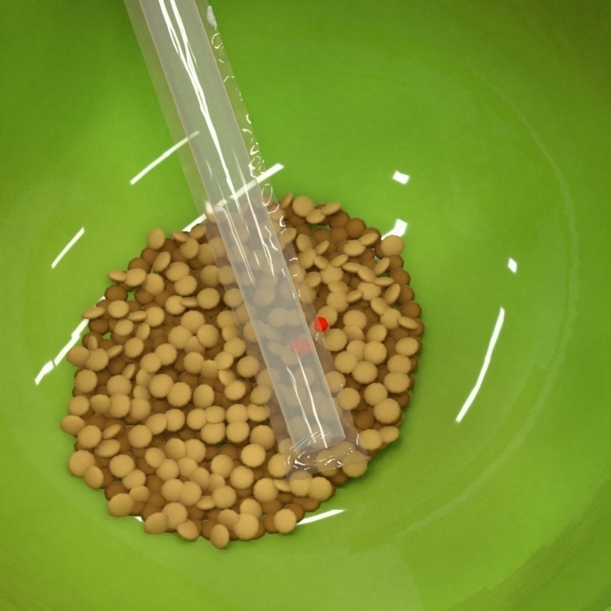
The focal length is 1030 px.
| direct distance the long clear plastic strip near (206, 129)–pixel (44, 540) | 0.096 meters. |
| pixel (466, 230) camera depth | 0.262 meters. |
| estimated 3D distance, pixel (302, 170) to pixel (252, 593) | 0.112 meters. |
